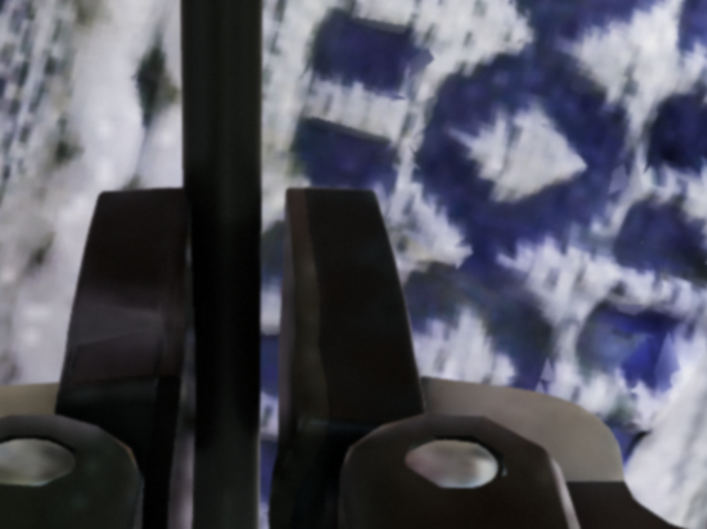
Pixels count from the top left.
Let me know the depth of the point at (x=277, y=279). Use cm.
35.9
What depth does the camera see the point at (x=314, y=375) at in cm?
11.2
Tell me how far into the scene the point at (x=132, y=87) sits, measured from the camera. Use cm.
34.1
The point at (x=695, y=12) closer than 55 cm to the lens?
yes
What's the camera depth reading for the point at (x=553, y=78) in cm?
35.6
